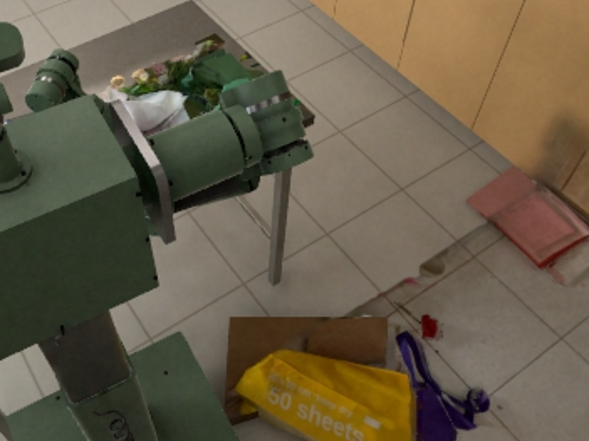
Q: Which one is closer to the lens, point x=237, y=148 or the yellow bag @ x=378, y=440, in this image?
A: Point x=237, y=148
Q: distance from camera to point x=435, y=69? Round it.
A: Approx. 2.9m
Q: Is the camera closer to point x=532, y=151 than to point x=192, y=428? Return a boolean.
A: False
